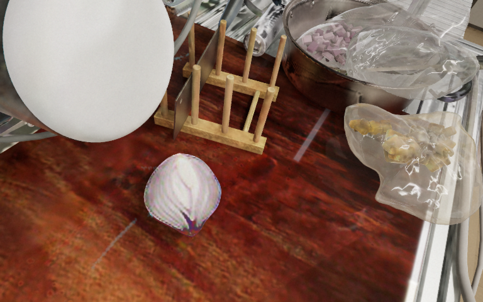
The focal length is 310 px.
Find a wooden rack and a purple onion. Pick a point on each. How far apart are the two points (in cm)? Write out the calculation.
Wooden rack: pixel (246, 142), depth ≈ 41.4 cm
Purple onion: pixel (168, 194), depth ≈ 32.7 cm
Difference in the image plane ≈ 10.1 cm
Depth difference = 41.4 - 32.7 = 8.7 cm
Total distance = sqrt(difference in the image plane^2 + depth difference^2) = sqrt(10.1^2 + 8.7^2) = 13.3 cm
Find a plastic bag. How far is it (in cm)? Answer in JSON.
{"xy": [423, 178], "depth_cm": 35.1}
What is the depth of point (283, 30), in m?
0.630
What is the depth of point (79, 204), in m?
0.348
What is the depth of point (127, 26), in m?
0.143
